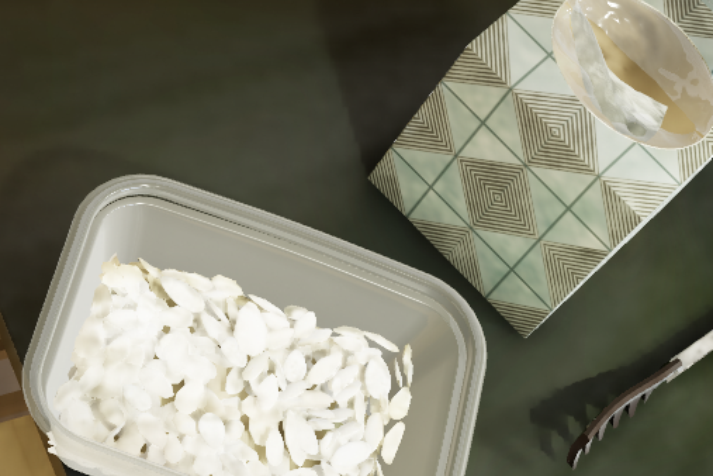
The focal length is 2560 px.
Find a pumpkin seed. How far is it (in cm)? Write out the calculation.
Position in the image: (175, 289)
Edge pixels: (164, 276), (199, 311)
Size in pixels = √((199 − 164)² + (311 − 276)²) = 49 px
Real size ≈ 2.2 cm
Distance = focal length × real size ÷ size in pixels = 2560 × 2.2 ÷ 49 = 114.9 cm
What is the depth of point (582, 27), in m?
1.15
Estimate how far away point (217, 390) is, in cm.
113.7
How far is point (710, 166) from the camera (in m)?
1.29
